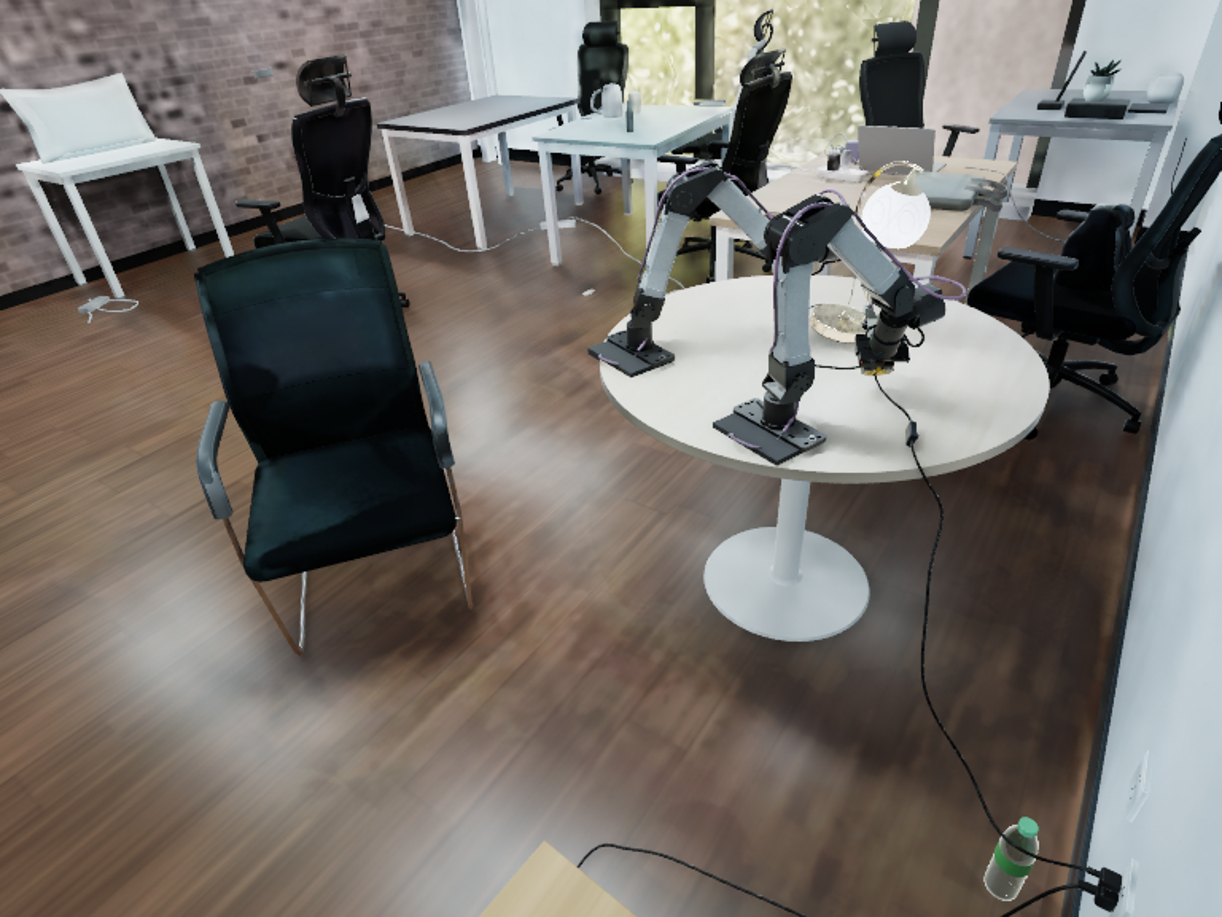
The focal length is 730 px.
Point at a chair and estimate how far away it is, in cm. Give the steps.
Position in the image: (331, 322)
Edge pixels: (269, 245), (353, 560)
Size in pixels = sqrt((353 - 269)^2 + (560 - 245)^2) = 326 px
Actual size: about 86.5 cm
Depth = focal length * actual size / size in pixels = 730 * 86.5 / 326 = 193.7 cm
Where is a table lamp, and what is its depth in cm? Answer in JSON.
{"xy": [906, 217], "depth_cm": 152.9}
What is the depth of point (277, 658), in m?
2.046
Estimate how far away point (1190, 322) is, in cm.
268.8
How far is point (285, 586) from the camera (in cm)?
228.6
